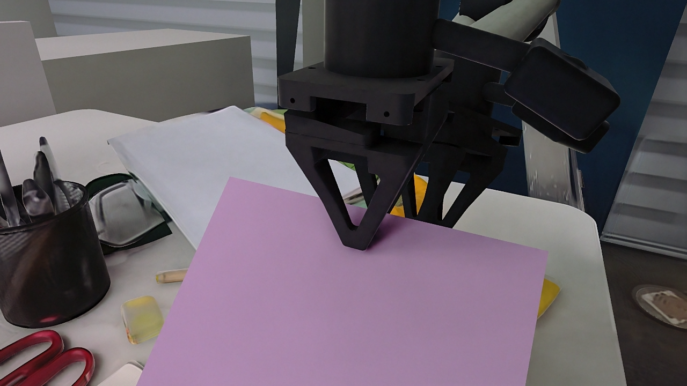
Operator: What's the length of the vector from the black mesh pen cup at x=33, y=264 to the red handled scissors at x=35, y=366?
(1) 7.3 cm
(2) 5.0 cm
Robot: (1) 7.3 cm
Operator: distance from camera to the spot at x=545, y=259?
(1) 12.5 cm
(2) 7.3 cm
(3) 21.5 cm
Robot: (3) 21.5 cm
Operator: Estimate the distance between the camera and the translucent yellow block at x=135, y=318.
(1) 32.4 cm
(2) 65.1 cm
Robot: (1) 32.4 cm
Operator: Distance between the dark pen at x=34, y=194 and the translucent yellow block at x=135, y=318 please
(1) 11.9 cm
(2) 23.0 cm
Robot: (1) 11.9 cm
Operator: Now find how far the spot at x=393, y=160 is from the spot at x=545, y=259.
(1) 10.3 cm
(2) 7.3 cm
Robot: (1) 10.3 cm
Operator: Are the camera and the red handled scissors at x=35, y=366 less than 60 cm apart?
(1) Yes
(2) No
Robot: (1) Yes
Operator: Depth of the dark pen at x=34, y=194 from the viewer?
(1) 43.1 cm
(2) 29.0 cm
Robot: (2) 29.0 cm
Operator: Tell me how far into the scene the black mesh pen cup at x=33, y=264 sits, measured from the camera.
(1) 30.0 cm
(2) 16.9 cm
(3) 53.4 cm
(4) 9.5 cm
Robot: (1) 30.0 cm
